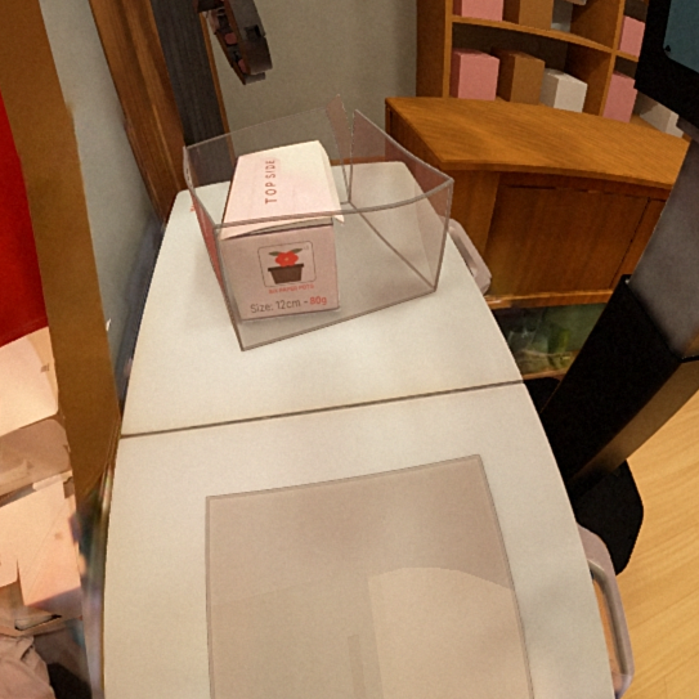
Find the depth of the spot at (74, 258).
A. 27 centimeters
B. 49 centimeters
B
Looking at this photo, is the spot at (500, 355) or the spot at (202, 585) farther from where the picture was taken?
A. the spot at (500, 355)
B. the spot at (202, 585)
A
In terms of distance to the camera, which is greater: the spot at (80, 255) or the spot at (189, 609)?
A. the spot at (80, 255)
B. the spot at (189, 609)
A
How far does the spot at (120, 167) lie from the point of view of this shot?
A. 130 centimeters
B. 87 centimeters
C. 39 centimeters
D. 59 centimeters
D
